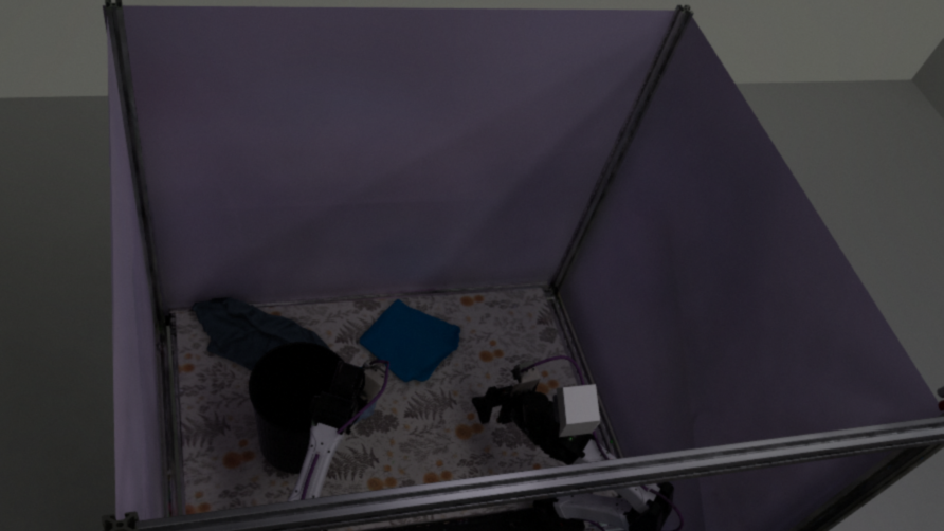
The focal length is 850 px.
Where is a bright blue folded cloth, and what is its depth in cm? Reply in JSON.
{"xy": [417, 344], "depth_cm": 240.4}
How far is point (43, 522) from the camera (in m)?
2.737
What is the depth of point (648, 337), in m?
2.189
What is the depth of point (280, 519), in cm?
103.2
